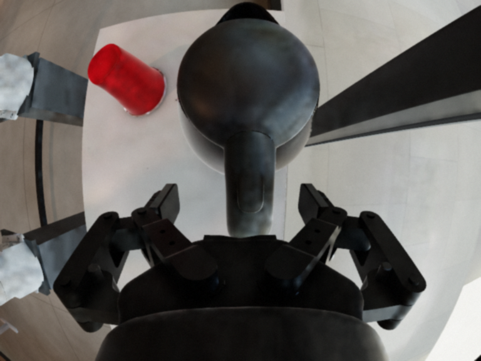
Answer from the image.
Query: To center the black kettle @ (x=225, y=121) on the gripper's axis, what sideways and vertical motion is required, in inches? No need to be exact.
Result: 0 to the left / 2 up
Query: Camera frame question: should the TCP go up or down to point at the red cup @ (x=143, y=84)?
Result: up
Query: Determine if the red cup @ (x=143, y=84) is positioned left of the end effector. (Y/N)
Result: Y
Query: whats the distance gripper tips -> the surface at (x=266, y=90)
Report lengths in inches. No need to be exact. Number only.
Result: 3
